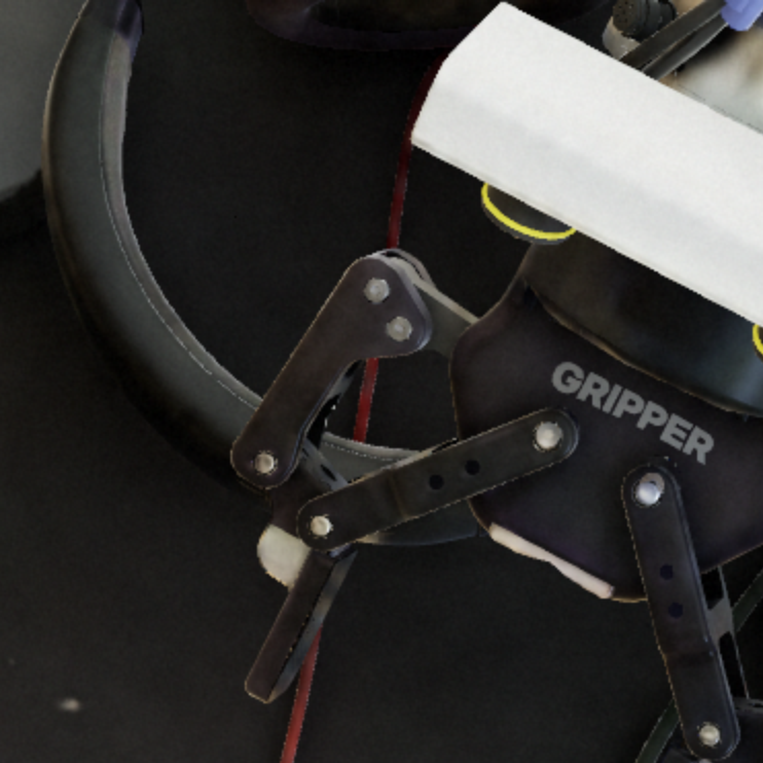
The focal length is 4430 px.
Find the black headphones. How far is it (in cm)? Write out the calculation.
Pixel: (198, 418)
Edge pixels: (70, 35), (202, 472)
Size in the image = √((202 - 70)² + (472 - 35)²) = 457 px
True size ≈ 12.2 cm
Distance from the camera = focal length · true size / size in the image = 4430 · 12.2 / 457 = 118.3 cm
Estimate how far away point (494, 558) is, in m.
1.203
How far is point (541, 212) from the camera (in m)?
0.905
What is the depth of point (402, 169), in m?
1.243
